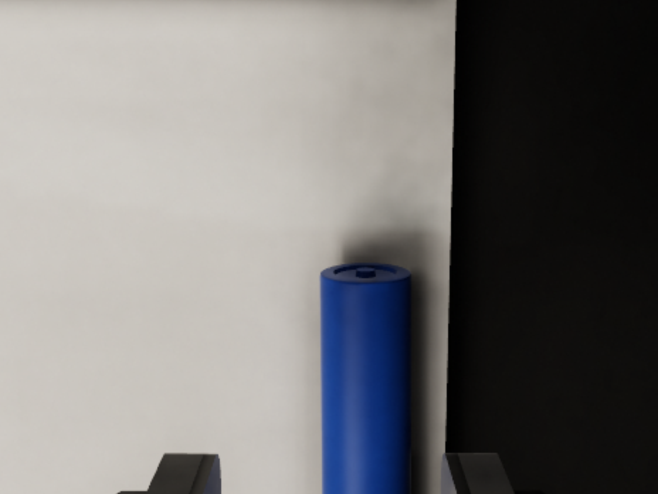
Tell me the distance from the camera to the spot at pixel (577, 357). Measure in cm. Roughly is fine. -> 20 cm
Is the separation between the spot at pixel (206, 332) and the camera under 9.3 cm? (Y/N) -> N
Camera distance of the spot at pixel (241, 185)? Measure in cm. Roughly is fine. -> 19 cm
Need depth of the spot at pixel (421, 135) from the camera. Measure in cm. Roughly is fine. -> 19 cm
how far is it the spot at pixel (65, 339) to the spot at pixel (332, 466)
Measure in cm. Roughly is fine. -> 5 cm
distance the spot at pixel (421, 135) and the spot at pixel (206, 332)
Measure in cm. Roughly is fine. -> 5 cm
